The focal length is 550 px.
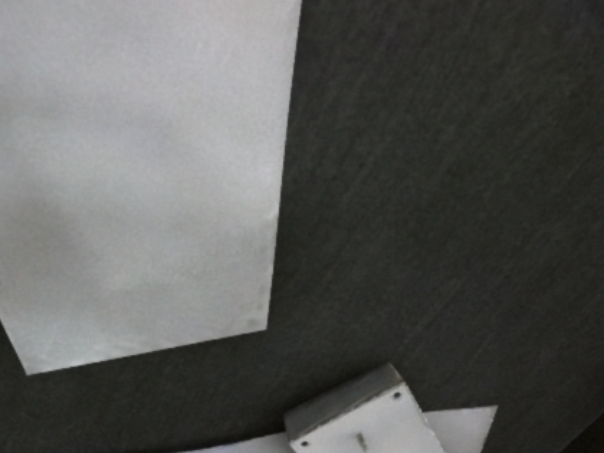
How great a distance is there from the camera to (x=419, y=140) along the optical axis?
264 mm

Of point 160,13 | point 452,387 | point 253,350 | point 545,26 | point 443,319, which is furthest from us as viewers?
point 452,387

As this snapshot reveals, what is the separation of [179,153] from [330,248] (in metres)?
0.096

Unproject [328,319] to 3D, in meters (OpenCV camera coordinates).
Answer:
(0.015, 0.053, 0.316)

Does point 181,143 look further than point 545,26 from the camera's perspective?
No

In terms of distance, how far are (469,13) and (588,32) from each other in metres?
0.059

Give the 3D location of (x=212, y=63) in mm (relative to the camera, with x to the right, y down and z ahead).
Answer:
(-35, -62, 216)

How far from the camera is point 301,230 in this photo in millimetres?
275

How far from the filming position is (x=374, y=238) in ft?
0.952

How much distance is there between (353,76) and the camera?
24.0 centimetres

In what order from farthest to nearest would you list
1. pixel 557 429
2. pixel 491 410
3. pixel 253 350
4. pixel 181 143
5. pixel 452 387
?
pixel 557 429
pixel 491 410
pixel 452 387
pixel 253 350
pixel 181 143

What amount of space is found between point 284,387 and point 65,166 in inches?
7.72

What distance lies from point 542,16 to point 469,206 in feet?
0.293

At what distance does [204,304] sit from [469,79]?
15.7 cm

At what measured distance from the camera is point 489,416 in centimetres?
40.2

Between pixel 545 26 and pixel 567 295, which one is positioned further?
pixel 567 295

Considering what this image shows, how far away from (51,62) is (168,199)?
2.83 inches

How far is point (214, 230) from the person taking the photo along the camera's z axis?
0.831 feet

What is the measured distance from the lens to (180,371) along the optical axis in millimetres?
307

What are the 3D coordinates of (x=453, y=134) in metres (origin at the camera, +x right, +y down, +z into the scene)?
(0.069, -0.042, 0.267)

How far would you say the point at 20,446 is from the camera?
0.304 metres

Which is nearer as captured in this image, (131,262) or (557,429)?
(131,262)

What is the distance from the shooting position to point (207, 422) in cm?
33.8
